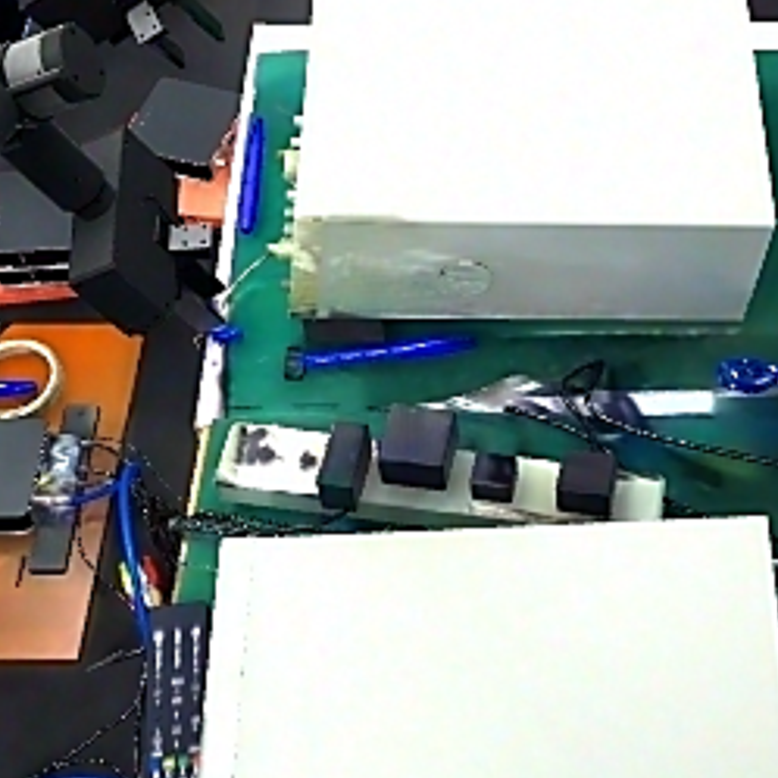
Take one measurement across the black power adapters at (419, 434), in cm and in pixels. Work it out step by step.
True span ≈ 6.6 cm
Opposite edges: (412, 486), (424, 406)
Span in pixels = √((424 − 412)² + (486 − 406)²) = 81 px
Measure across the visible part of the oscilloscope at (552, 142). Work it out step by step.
True span ≈ 41.1 cm
Opposite edges: (290, 140), (764, 144)
Span in pixels = √((764 − 290)² + (144 − 140)²) = 474 px
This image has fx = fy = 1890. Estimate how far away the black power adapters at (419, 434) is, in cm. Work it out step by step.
Distance = focal length × true span / span in pixels = 1890 × 6.6 / 81 = 154.0 cm
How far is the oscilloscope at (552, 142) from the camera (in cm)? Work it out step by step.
Distance = focal length × true span / span in pixels = 1890 × 41.1 / 474 = 163.9 cm
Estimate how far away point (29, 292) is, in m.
1.93
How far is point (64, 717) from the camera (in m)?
1.65
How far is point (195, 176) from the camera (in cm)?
201.9
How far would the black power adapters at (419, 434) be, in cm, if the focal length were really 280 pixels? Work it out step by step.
Distance = focal length × true span / span in pixels = 280 × 6.6 / 81 = 22.8 cm
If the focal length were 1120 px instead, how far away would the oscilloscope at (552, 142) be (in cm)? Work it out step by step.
Distance = focal length × true span / span in pixels = 1120 × 41.1 / 474 = 97.1 cm
